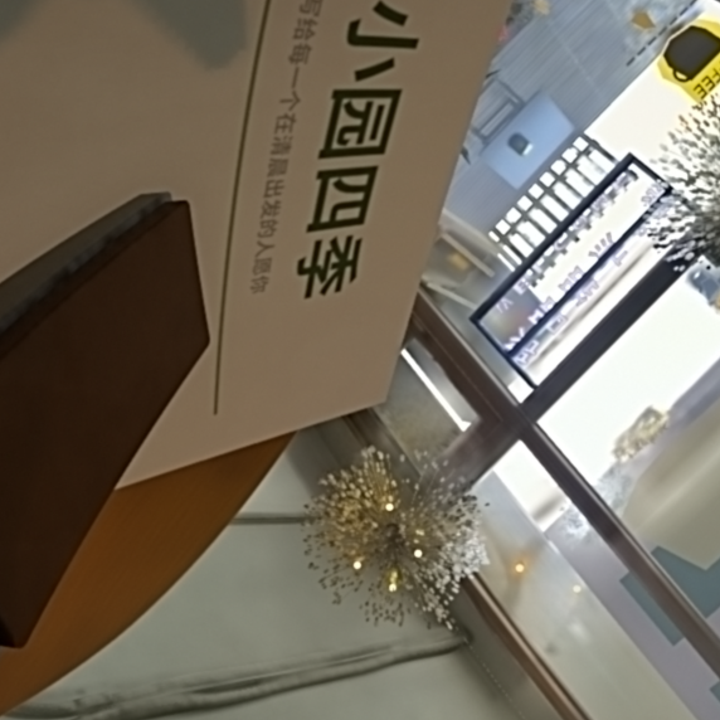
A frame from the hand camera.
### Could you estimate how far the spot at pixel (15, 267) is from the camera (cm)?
14 cm

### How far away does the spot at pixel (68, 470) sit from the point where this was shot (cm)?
6 cm

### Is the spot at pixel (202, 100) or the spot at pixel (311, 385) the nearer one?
the spot at pixel (202, 100)

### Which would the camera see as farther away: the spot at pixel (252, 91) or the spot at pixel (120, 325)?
the spot at pixel (252, 91)

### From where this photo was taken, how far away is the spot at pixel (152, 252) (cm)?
8 cm

